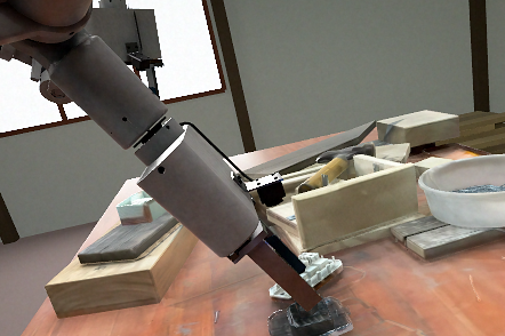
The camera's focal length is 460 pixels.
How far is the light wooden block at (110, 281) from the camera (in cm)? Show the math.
Physical size ~ 19.7 cm
Opposite edges: (51, 302), (188, 256)
Size in pixels = sqrt((188 - 51)**2 + (302 - 256)**2) = 145 px
Distance from the camera = focal length * physical size / size in pixels = 460 * 19.7 / 145 = 62.5 cm
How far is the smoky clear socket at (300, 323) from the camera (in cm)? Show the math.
Physical size ~ 8.9 cm
Opposite edges: (269, 335), (348, 307)
Size in pixels = sqrt((348 - 269)**2 + (335 - 307)**2) = 84 px
Distance from the camera = focal length * physical size / size in pixels = 460 * 8.9 / 84 = 48.7 cm
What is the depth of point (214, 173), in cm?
35.3
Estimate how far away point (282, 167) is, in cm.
86.6
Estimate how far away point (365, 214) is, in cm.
65.5
